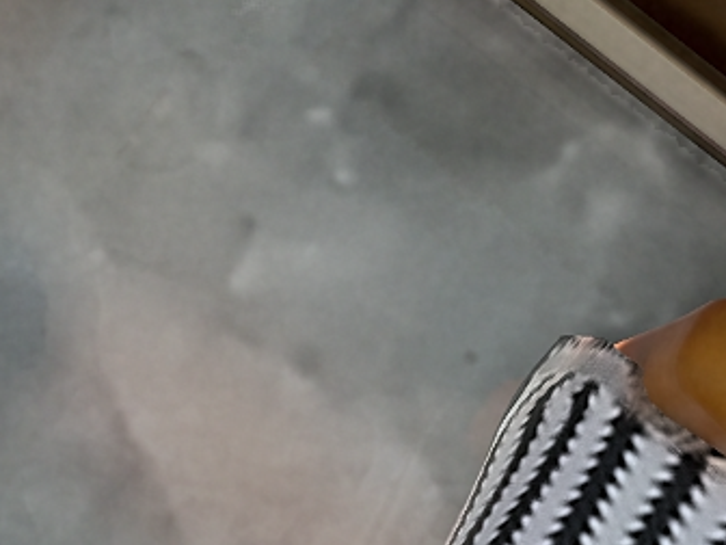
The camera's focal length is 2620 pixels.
How far from the camera would you say point (610, 541) is? (in feet) Just the number.

7.8

What's the range from the camera to point (621, 520)? (in feet) Just the number.

7.8

Please determine how far apart point (582, 414) and point (616, 463) are. (in feet) Just the number.

0.2

How far from the camera would you say point (711, 487) is? (in feet) Just the number.

7.9

Where along the depth axis is point (582, 414), counting from the camera? (in feet) Just the number.

8.0

how far away is point (556, 368) from the camera in this shot
(in feet) Just the number.

8.5

Give the depth of point (616, 463) relative to the camera. (in feet) Just the number.

7.9

